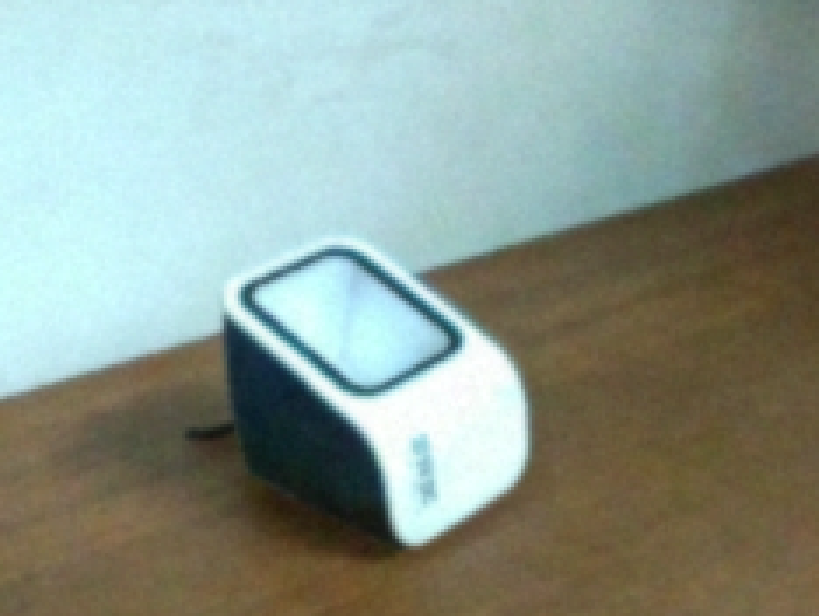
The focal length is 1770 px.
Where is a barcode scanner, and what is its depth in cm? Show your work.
Location: (306, 330)
Edge pixels: (224, 313), (520, 475)
Size in pixels = sqrt((520 - 224)^2 + (475 - 313)^2) = 337 px
Real size: about 14.5 cm
Depth = focal length * real size / size in pixels = 1770 * 14.5 / 337 = 76.2 cm
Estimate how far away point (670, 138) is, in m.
1.064
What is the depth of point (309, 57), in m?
0.889
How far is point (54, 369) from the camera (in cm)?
86.1
